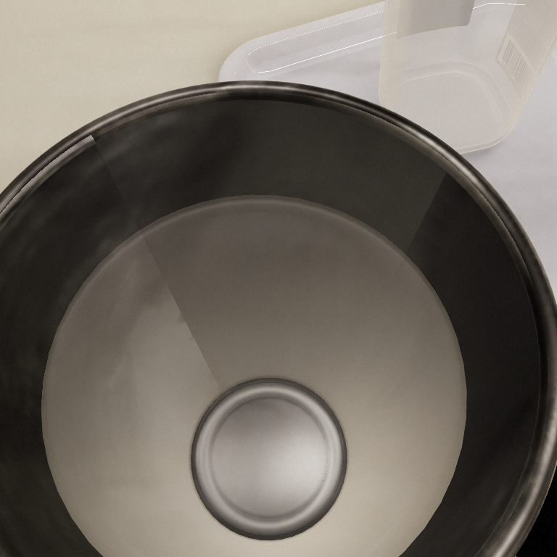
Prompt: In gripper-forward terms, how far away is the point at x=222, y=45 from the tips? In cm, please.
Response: 24.3cm

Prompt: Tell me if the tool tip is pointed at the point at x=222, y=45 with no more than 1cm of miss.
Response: no

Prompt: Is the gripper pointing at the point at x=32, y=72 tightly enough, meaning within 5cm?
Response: no

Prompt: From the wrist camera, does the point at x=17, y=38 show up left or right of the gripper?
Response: left

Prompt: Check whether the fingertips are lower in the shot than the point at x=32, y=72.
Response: yes

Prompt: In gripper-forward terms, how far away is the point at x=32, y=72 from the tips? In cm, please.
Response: 22.7cm

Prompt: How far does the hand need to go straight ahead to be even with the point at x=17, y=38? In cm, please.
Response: 24.9cm

